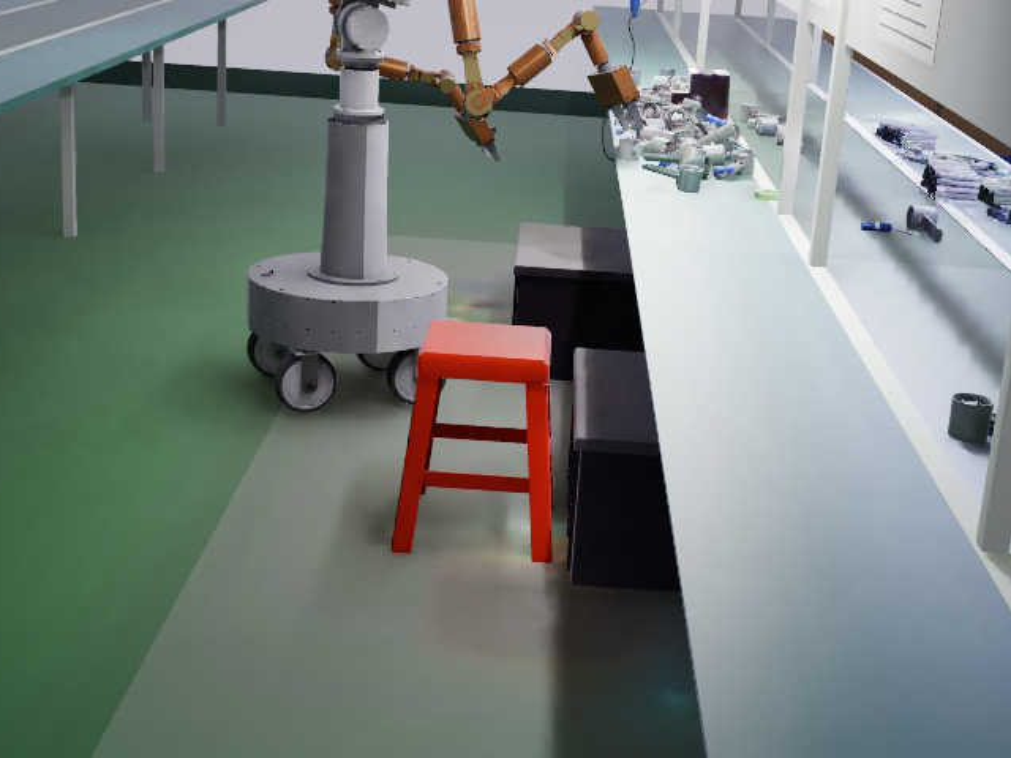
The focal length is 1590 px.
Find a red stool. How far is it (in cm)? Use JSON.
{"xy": [441, 343], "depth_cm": 341.1}
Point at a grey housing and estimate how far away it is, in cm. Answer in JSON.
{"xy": [962, 400], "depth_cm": 208.3}
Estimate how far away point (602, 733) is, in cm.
276.5
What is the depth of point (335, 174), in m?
4.20
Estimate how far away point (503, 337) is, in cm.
348.7
